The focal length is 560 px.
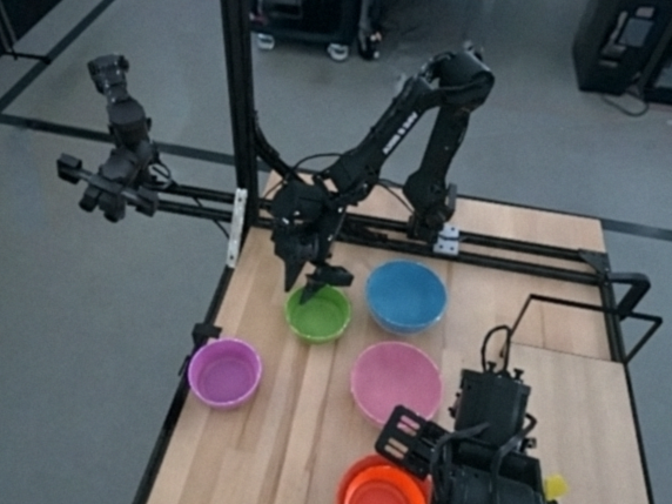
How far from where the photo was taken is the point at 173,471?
0.869 metres

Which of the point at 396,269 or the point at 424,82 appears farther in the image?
the point at 396,269

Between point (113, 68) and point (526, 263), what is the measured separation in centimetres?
94.0

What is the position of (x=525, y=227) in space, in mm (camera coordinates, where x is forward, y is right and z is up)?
(1244, 415, 55)

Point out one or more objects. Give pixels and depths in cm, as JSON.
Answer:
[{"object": "blue bowl", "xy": [397, 288], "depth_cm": 109.7}, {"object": "purple bowl", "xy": [235, 371], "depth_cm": 97.7}]

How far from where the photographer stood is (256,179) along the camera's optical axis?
3.598 ft

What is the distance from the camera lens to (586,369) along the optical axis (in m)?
0.979

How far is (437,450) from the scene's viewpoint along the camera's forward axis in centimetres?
45.8

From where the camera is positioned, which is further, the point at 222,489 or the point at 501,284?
the point at 501,284

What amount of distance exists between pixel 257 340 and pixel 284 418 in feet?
0.511

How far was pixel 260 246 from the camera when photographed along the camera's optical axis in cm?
116.2

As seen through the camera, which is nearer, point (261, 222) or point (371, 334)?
point (371, 334)

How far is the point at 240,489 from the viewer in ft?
2.822

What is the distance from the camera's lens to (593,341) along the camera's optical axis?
106.9cm

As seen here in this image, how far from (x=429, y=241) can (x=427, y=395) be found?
326 mm

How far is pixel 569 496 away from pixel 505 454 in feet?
1.597

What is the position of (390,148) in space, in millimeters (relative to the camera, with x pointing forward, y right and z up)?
(908, 88, 169)

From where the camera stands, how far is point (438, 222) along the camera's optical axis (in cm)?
108.5
